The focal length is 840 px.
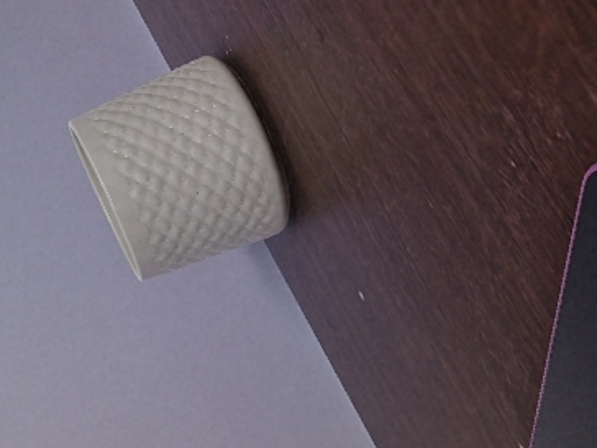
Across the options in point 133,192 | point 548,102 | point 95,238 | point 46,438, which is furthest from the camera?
point 95,238

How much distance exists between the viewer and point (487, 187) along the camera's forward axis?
0.767 feet

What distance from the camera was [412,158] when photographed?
273mm

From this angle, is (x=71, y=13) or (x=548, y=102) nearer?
(x=548, y=102)

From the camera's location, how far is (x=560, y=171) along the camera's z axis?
0.647 ft

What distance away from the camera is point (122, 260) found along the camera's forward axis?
579mm

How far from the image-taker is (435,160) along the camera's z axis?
0.845 ft

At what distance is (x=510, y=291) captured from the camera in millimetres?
247

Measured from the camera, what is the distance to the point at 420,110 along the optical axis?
0.830 feet

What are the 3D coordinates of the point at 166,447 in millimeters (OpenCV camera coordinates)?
(-84, 142, 532)

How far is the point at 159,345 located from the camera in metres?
0.56

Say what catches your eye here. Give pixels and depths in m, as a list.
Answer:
- cream mug (176, 146): 0.402 m

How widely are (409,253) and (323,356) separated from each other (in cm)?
26.3

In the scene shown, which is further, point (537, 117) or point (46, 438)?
point (46, 438)

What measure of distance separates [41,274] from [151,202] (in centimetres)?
20.5

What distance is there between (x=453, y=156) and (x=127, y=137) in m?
0.20

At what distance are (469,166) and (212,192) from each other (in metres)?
0.19

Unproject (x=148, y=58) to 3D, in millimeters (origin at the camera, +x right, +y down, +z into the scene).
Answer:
(-114, -126, 645)
